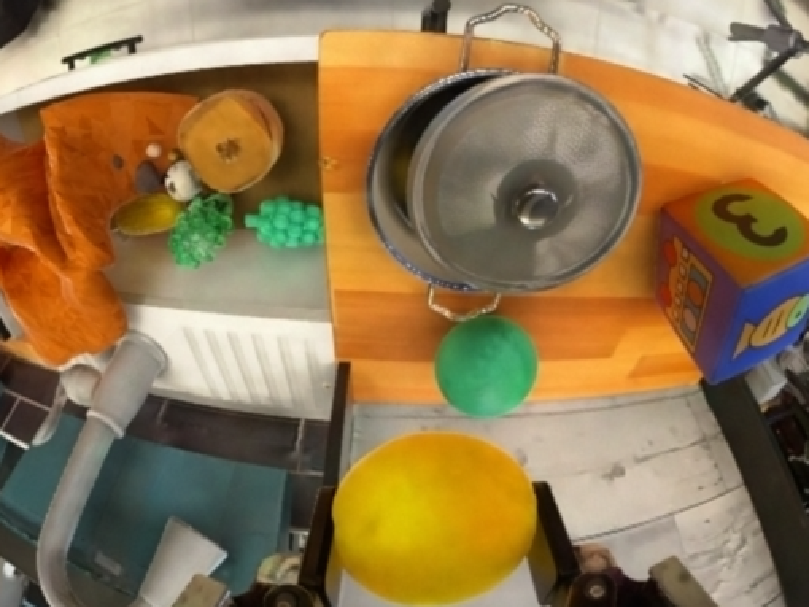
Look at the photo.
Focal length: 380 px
Question: Are my finger tips less than 9 centimetres off from the cube?
Answer: Nope.

Question: To aim at the grapes at <294, 221>, where should the TCP go, across and up or down, in cm? Spell it out.
Answer: Left nine centimetres, up six centimetres.

Question: How far does the arm still need to advance before the fingertips are even with the lid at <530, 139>, in cm? Spell it out.
Answer: Five centimetres.

Question: What does the arm have to do, in the gripper's frame, to bring its fingertips to the orange towel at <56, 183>, in cm? Spell it out.
Answer: Left twenty-one centimetres, up eleven centimetres, forward seven centimetres.

Question: image from the wrist: is it up or down to get on the lid
Answer: Up.

Question: Side of the lid with respect to the end effector: left or right?
Answer: Right.

Question: Teleop check — nudging the hand 10 centimetres forward, would it still be short of the grapes at <294, 221>?
Answer: Yep.

